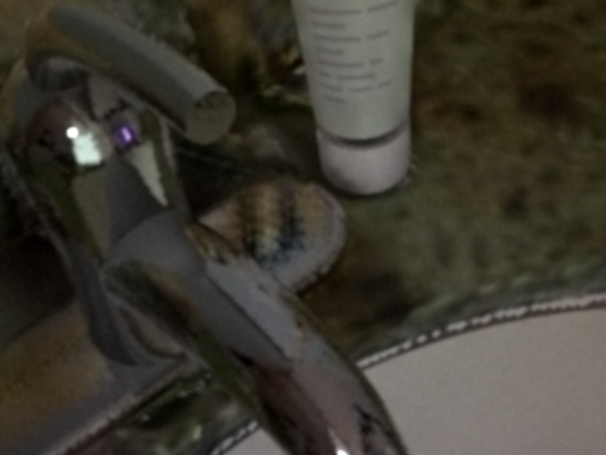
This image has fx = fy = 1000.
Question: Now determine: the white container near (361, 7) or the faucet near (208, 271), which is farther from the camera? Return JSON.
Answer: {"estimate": "white container"}

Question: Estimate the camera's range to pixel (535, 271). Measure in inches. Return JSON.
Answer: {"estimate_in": 13.7}

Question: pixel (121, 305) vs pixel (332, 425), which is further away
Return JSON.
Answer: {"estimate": "pixel (121, 305)"}

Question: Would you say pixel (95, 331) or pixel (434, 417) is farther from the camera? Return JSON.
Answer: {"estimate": "pixel (434, 417)"}

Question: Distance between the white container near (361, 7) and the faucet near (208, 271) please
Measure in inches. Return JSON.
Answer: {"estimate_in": 4.5}

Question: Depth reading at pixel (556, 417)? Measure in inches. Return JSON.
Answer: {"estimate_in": 16.2}

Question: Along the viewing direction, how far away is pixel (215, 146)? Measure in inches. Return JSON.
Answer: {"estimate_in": 15.8}

